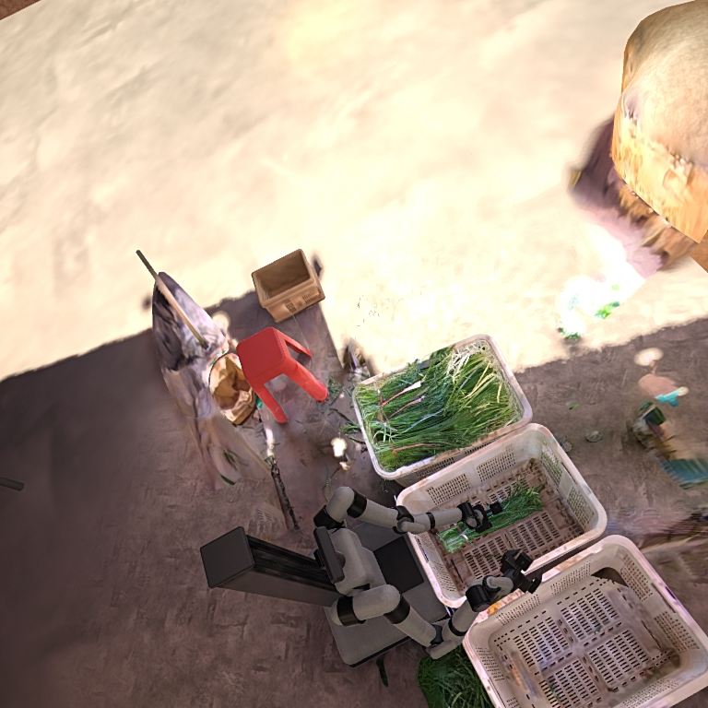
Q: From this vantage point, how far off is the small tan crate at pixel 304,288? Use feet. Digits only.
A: 10.2
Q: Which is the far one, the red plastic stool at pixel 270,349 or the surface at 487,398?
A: red plastic stool at pixel 270,349
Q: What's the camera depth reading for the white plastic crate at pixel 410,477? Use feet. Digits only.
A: 7.8
